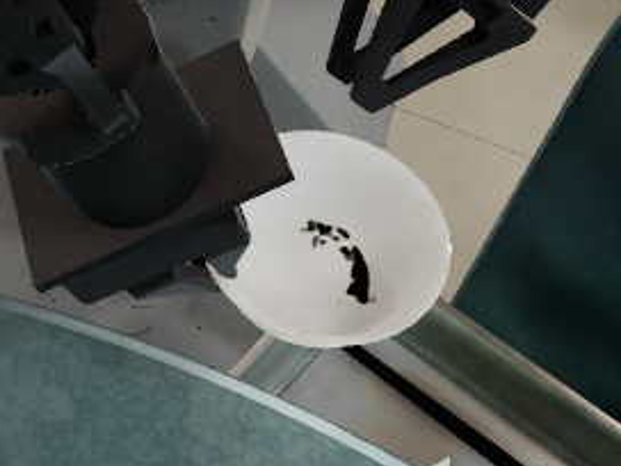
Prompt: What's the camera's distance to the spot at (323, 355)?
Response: Somewhere near 35.1 in.

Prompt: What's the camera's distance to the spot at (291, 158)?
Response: Somewhere near 19.9 in.

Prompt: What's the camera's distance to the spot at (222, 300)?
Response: Somewhere near 44.7 in.

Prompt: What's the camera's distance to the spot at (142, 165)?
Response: Somewhere near 13.3 in.

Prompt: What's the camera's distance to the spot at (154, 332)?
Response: Somewhere near 43.1 in.

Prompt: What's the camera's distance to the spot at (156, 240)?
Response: Somewhere near 14.5 in.

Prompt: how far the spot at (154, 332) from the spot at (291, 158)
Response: ~24.7 in

